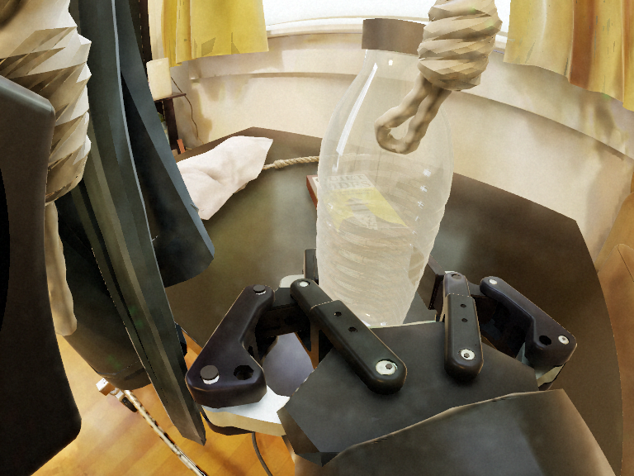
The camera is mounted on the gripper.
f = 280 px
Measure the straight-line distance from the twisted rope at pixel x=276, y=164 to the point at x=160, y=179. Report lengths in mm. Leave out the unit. 474
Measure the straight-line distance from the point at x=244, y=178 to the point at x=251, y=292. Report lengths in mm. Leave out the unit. 345
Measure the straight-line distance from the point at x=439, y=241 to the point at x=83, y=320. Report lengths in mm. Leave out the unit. 367
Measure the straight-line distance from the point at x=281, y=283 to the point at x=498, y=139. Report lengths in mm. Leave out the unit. 926
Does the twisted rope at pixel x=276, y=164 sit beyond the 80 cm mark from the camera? Nope
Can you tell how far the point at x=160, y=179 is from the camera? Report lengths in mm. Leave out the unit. 52
